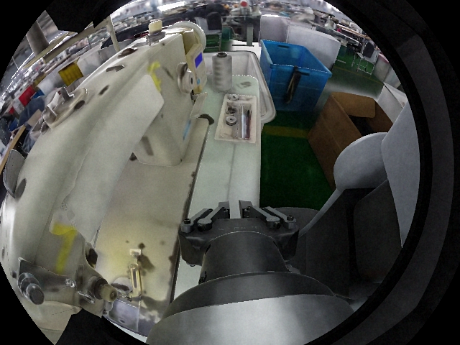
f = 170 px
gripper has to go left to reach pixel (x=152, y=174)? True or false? True.
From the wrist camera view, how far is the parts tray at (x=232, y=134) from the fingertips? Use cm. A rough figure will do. 20 cm.
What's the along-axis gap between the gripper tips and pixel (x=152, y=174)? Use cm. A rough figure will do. 9 cm.
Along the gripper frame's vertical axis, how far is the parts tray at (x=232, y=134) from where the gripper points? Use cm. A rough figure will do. Up by 11 cm.
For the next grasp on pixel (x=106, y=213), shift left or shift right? Left.
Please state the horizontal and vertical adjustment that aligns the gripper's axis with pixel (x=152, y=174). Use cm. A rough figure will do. Left by 16 cm / up by 3 cm.
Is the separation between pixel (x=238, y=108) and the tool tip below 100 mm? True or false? False.
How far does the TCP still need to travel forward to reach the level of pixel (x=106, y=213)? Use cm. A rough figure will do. 4 cm.
